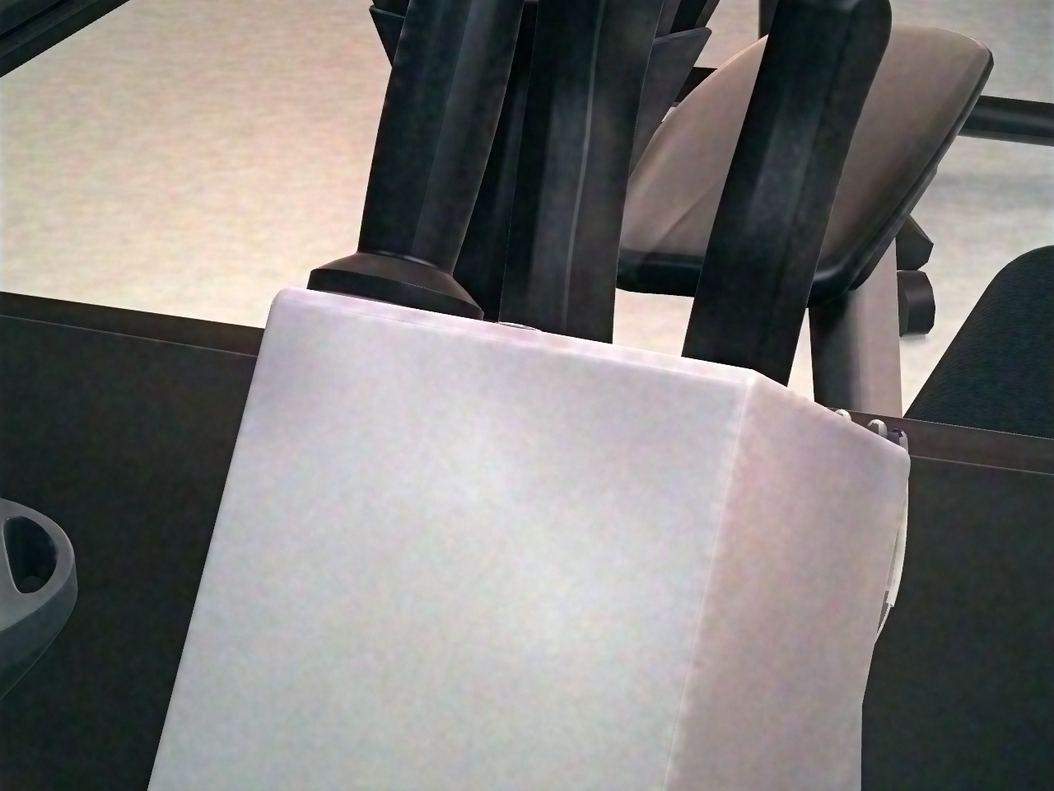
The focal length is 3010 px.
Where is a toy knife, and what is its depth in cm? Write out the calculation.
Position in the image: (766, 312)
Endpoints: (731, 162), (836, 193)
Apparent size = √((836 − 731)² + (193 − 162)²) = 109 px
True size ≈ 1.4 cm
Depth = focal length × true size / apparent size = 3010 × 1.4 / 109 = 38.7 cm
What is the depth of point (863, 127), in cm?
102.3
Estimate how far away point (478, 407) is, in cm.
37.3
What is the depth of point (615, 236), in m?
0.39
